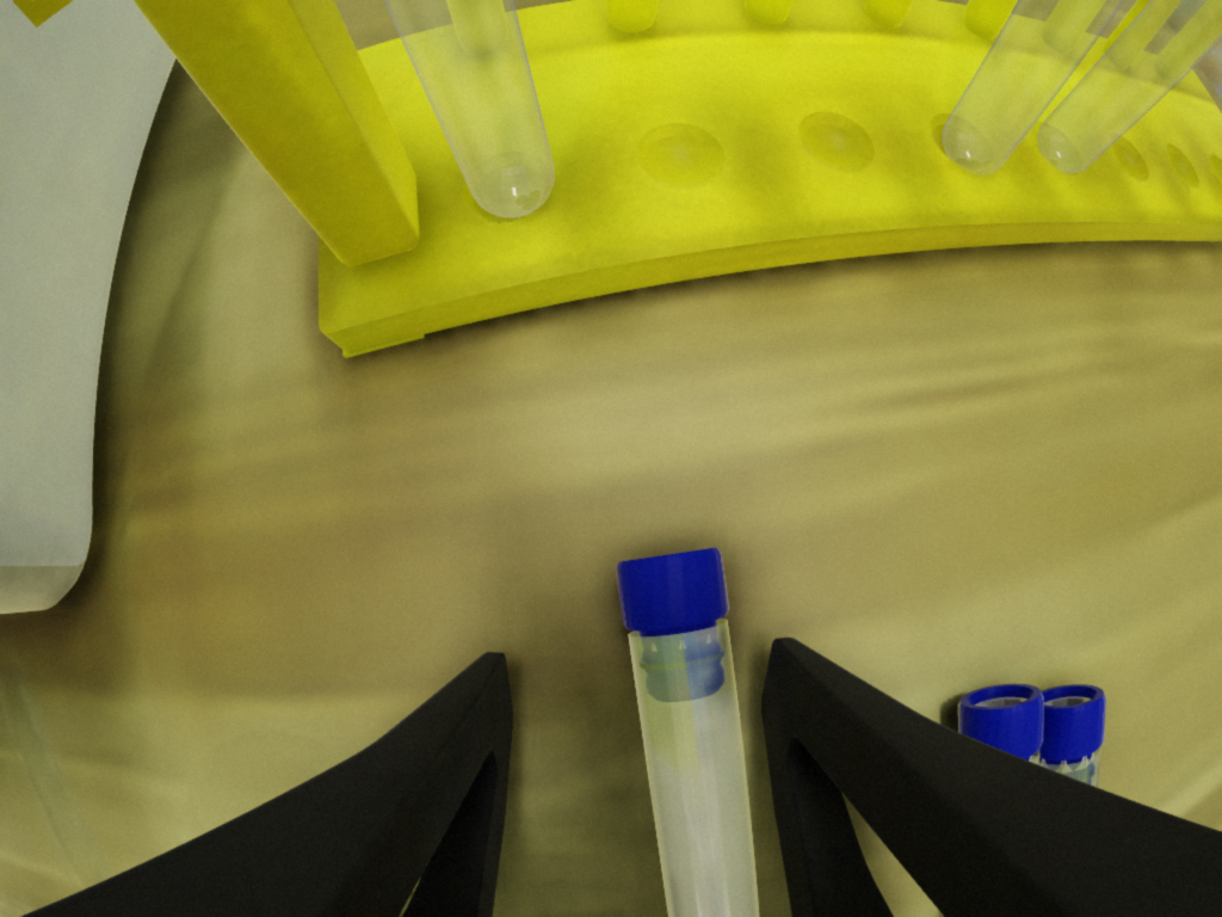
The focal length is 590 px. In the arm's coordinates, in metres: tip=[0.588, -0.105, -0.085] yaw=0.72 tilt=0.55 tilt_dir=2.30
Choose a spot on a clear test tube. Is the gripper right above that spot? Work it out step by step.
Clear test tube: pixel (485, 106)
Going straight down, the gripper lands at: (637, 678)
Error right in the image ≈ -0.020 m
Error up in the image ≈ 0.076 m
Image right, in the arm's axes = (cos(yaw), sin(yaw)) = (cos(0.72), sin(0.72)) = (0.752, 0.659)
Image up, in the arm's axes = (-sin(yaw), cos(yaw)) = (-0.659, 0.752)
Move = error right × image right + error up × image up = -0.020 × (0.752, 0.659) + 0.076 × (-0.659, 0.752) = (-0.065, 0.044) m
New position = tip + move = (0.588, -0.105) + (-0.065, 0.044) = (0.523, -0.061) m
Distance to move = √((-0.065)² + 0.044²) = 0.078 m
Lined up (within 0.02 m)? 0.078 ≥ 0.02, so no
